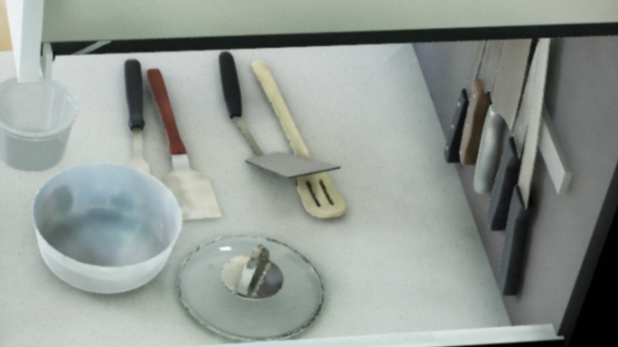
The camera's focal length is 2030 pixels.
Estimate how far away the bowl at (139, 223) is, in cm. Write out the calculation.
Actual size: about 17.5 cm
Opposite edges: (34, 227), (181, 227)
Size in the image = 181 - 34 = 147 px
Distance = focal length * actual size / size in the image = 2030 * 17.5 / 147 = 241.7 cm
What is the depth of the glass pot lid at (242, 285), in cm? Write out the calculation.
Actual size: about 17.4 cm
Opposite edges: (178, 273), (322, 302)
Size in the image = sqrt((322 - 178)^2 + (302 - 273)^2) = 147 px
Distance = focal length * actual size / size in the image = 2030 * 17.4 / 147 = 240.3 cm
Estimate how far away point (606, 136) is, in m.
2.099
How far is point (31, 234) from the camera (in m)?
2.444
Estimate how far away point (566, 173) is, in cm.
219.4
